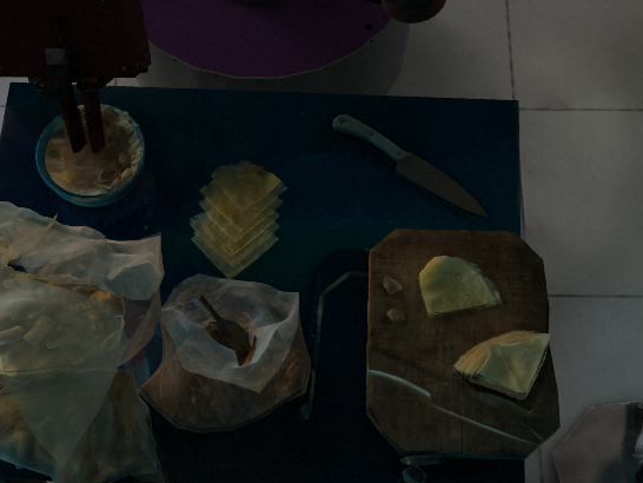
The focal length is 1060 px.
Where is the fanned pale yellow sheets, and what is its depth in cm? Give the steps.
Location: (243, 184)
Endpoints: (226, 195), (260, 165)
Size in the image = sqrt((260 - 226)^2 + (195 - 165)^2) = 45 px
Real size ≈ 5.4 cm
Depth = focal length * real size / size in the image = 1060 * 5.4 / 45 = 127.2 cm
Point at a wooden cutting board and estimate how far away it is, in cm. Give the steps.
Location: (424, 404)
Endpoints: (449, 229), (466, 458)
Size in the image = sqrt((466 - 449)^2 + (458 - 229)^2) = 230 px
Real size ≈ 24.4 cm
Depth = focal length * real size / size in the image = 1060 * 24.4 / 230 = 112.5 cm
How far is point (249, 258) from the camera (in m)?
1.164
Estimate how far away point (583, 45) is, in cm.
216.7
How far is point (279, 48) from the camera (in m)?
1.792
